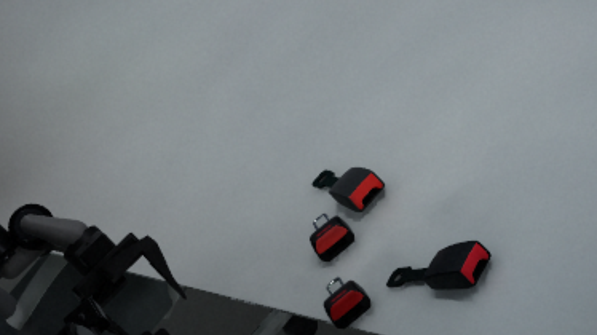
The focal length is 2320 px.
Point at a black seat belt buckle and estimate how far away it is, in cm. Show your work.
Location: (359, 189)
Edges: (336, 202), (359, 167)
Apparent size = √((359 − 336)² + (202 − 167)²) = 42 px
Actual size ≈ 5.2 cm
Depth = focal length × actual size / apparent size = 2320 × 5.2 / 42 = 287.2 cm
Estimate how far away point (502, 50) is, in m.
2.982
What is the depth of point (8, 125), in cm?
381.2
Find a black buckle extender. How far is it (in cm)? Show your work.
Location: (331, 243)
Edges: (312, 247), (346, 222)
Apparent size = √((346 − 312)² + (247 − 222)²) = 42 px
Actual size ≈ 5.1 cm
Depth = focal length × actual size / apparent size = 2320 × 5.1 / 42 = 281.7 cm
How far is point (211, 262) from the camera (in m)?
3.044
